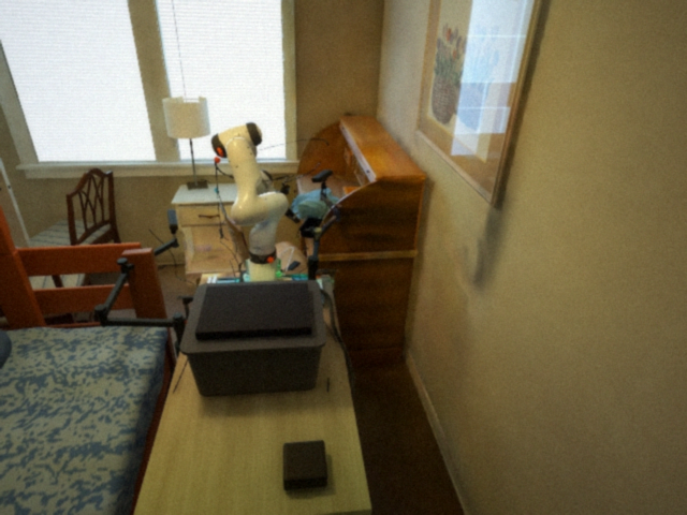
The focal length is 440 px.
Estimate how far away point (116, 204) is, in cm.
331.9
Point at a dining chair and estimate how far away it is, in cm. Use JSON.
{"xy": [58, 231], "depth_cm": 307.9}
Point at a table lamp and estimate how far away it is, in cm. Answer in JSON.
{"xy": [180, 122], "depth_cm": 288.4}
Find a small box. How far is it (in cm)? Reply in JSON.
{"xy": [302, 455], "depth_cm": 123.3}
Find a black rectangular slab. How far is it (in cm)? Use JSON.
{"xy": [253, 303], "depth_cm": 150.3}
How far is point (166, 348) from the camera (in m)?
2.101
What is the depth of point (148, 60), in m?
2.866
